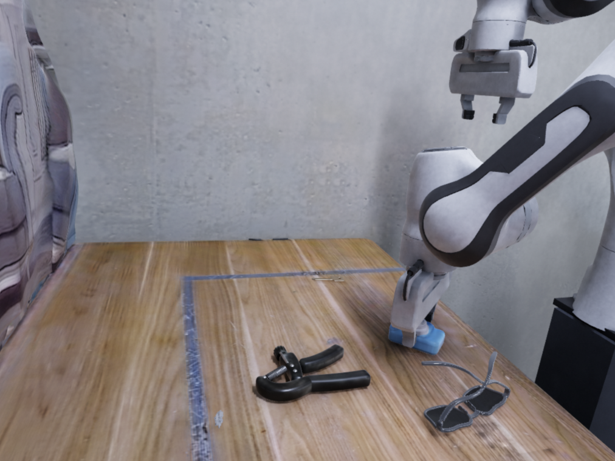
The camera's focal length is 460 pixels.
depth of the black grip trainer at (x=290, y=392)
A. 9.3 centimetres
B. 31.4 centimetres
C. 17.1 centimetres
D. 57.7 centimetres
D. 57.7 centimetres
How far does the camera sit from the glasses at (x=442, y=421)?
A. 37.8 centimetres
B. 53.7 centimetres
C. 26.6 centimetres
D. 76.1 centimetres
B. 53.7 centimetres
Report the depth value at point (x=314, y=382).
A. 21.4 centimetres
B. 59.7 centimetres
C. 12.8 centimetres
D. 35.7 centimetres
B. 59.7 centimetres
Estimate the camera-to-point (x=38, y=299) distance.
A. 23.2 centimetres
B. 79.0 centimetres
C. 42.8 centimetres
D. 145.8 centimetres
B. 79.0 centimetres
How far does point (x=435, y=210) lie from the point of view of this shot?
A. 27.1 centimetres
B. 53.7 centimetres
B. 53.7 centimetres
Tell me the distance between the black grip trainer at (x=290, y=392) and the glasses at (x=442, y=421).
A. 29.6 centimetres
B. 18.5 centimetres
B. 18.5 centimetres
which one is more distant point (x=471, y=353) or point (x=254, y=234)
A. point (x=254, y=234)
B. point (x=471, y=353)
A. point (x=254, y=234)
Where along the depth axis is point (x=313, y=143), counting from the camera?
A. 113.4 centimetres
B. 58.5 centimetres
A. 113.4 centimetres
